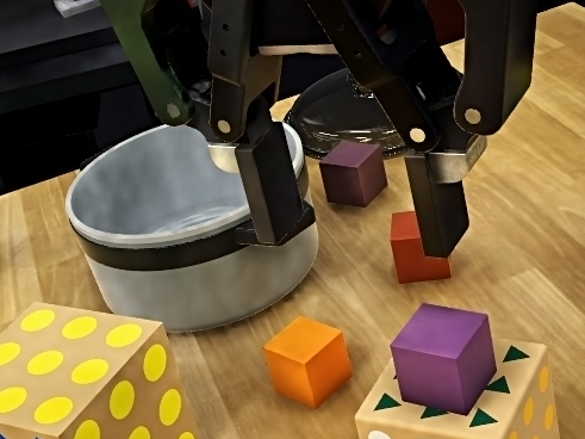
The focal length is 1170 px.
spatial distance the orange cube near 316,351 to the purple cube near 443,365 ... 11.2 centimetres.
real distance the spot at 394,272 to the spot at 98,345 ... 18.0 centimetres.
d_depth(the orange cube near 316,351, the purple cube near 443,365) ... 10.5 centimetres.
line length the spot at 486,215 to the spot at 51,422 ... 27.7 centimetres.
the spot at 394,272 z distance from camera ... 58.3 centimetres.
